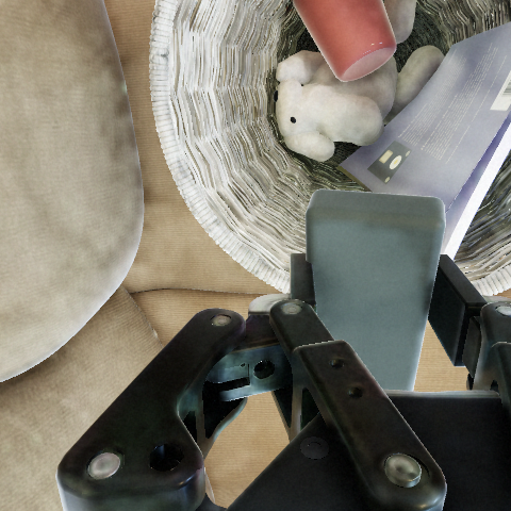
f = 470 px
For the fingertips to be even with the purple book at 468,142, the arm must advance 15.6 centimeters.
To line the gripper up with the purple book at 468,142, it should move 9.1 centimeters to the right and 2.2 centimeters up.
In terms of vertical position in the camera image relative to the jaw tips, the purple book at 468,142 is further up.
